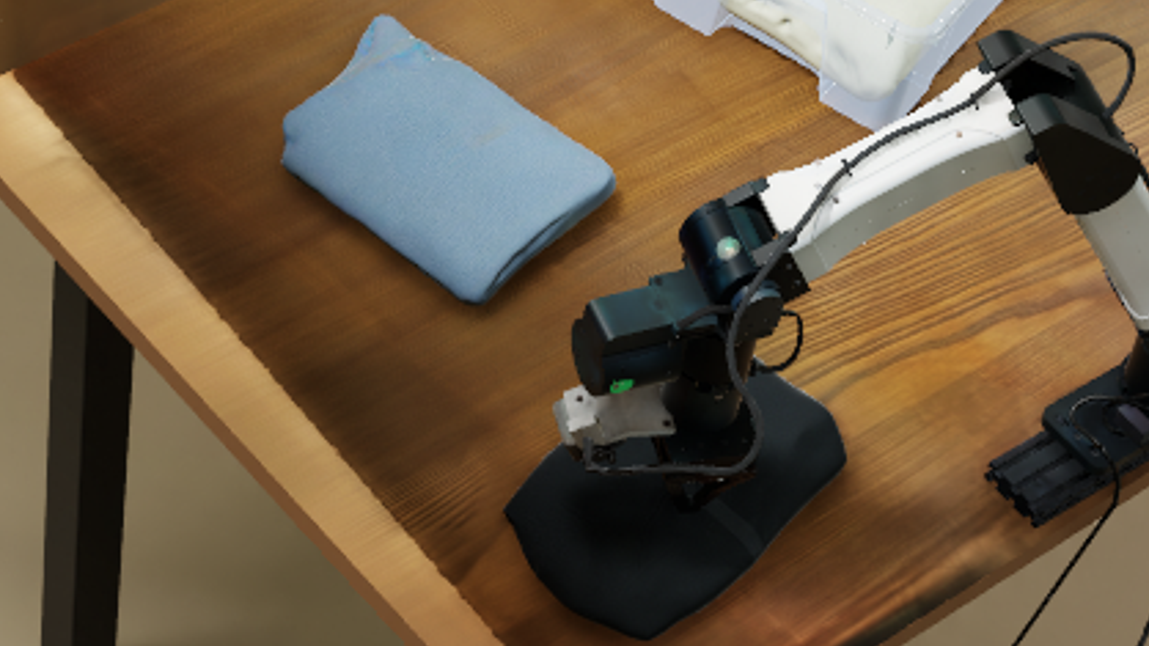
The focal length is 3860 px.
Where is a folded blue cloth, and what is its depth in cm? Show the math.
Pixel: (490, 199)
Edges: (332, 81), (549, 244)
Size in the image = √((549 − 332)² + (244 − 81)²) = 271 px
True size ≈ 22.3 cm
Depth = focal length × true size / size in the image = 3860 × 22.3 / 271 = 317.6 cm
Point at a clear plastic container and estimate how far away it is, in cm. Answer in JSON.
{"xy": [872, 75], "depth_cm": 311.4}
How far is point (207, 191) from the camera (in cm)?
299.6
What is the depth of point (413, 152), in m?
3.000
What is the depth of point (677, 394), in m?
2.701
